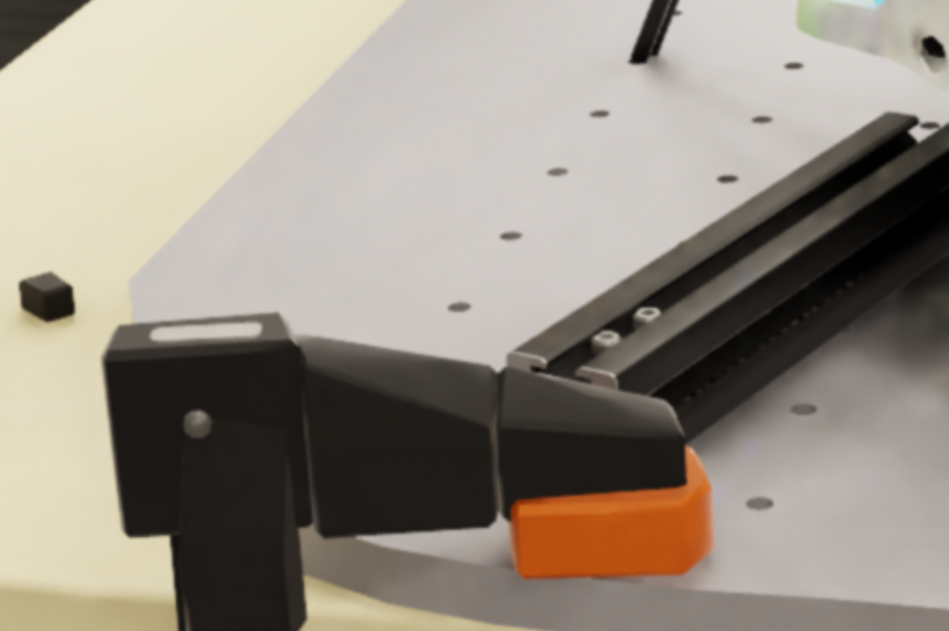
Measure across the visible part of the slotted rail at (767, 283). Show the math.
Actual size ≈ 3.4 cm
Edges: (724, 216), (812, 353)
Size in pixels = √((812 − 724)² + (353 − 216)²) = 163 px
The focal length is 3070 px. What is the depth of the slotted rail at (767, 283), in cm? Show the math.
Depth = focal length × actual size / size in pixels = 3070 × 3.4 / 163 = 64.0 cm
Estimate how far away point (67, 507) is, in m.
0.619
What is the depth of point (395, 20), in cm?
86.7
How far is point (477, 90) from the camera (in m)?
0.805
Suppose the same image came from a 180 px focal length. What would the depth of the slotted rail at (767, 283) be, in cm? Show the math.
Depth = focal length × actual size / size in pixels = 180 × 3.4 / 163 = 3.8 cm
